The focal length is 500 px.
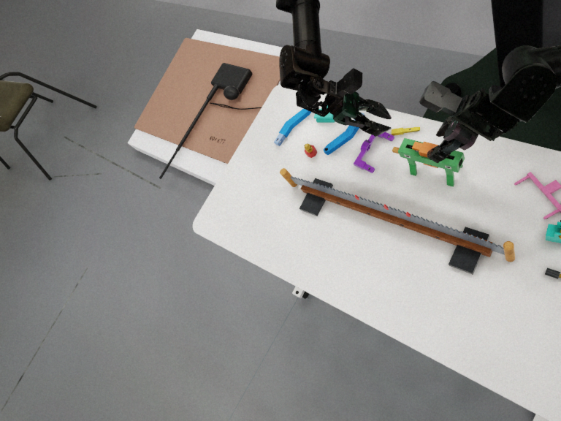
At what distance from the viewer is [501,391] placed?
42.80 inches

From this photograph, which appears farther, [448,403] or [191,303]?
[191,303]

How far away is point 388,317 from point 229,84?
1.881 meters

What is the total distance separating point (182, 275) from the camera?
2.590m

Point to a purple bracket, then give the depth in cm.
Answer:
[361, 162], 144.5 cm

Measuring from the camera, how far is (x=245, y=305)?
7.747ft

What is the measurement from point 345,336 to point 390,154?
3.139 feet

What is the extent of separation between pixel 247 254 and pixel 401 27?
1.707 m

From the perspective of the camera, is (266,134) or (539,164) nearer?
(539,164)

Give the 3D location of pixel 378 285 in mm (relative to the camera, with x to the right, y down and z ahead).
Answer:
(255, 195, 1301)

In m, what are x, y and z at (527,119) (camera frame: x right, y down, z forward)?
(0.452, -0.166, 0.912)

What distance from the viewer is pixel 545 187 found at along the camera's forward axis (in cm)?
120.9

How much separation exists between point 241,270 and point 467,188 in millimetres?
1379

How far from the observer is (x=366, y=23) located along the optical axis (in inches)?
107.06

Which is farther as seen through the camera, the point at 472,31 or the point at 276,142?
the point at 472,31

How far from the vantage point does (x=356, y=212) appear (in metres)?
1.413

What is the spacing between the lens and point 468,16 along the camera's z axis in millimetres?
2452

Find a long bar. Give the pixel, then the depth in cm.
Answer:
[461, 261], 122.0 cm

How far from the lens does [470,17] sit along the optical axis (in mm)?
2447
